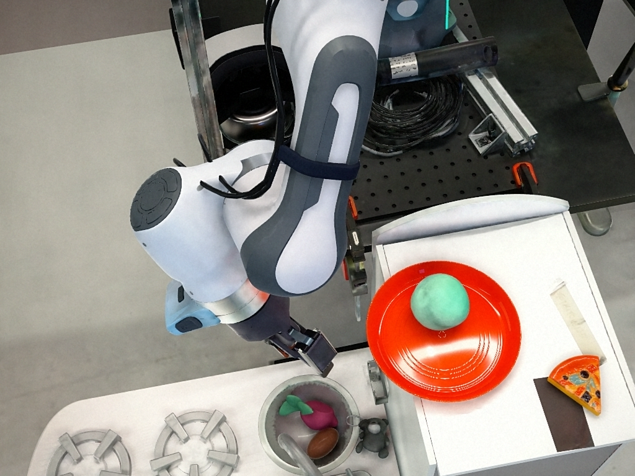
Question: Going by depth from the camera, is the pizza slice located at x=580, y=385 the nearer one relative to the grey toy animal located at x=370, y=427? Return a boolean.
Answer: true

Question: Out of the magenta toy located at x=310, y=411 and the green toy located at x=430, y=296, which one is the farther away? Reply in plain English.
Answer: Of the magenta toy located at x=310, y=411 and the green toy located at x=430, y=296, the one with the larger depth is the magenta toy.

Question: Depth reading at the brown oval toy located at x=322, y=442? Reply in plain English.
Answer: By my estimate, the brown oval toy located at x=322, y=442 is 137 centimetres from the camera.

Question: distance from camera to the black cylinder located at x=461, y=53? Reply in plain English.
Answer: The black cylinder located at x=461, y=53 sits 128 centimetres from the camera.

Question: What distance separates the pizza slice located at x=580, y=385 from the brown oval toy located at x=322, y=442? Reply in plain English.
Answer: The estimated distance from the brown oval toy located at x=322, y=442 to the pizza slice located at x=580, y=385 is 51 centimetres.

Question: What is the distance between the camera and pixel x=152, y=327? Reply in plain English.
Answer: By my estimate, pixel x=152, y=327 is 195 centimetres from the camera.

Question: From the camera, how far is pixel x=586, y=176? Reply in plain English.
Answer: Seen from the camera, pixel x=586, y=176 lies at a depth of 126 centimetres.

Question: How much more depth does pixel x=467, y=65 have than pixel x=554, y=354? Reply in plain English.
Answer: The depth of pixel x=467, y=65 exceeds that of pixel x=554, y=354 by 27 centimetres.

